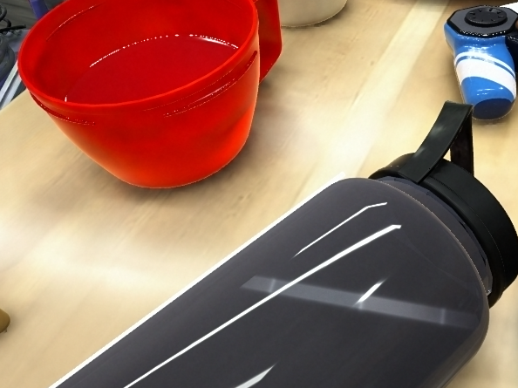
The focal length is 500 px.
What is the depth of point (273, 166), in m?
0.323
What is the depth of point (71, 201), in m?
0.321
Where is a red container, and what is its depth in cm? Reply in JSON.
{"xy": [172, 57], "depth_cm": 34.2}
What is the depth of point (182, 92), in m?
0.251
